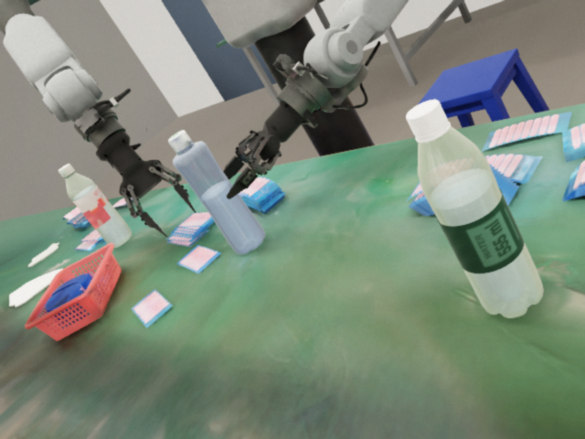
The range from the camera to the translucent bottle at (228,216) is 978mm.
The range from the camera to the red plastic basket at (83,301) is 1099mm.
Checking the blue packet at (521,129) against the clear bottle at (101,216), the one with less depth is the blue packet.
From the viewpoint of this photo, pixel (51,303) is 1149mm away.
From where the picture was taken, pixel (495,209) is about 517mm away.
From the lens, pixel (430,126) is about 493mm away.
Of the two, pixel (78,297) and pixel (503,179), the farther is pixel (78,297).
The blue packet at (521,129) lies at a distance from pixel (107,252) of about 833mm.
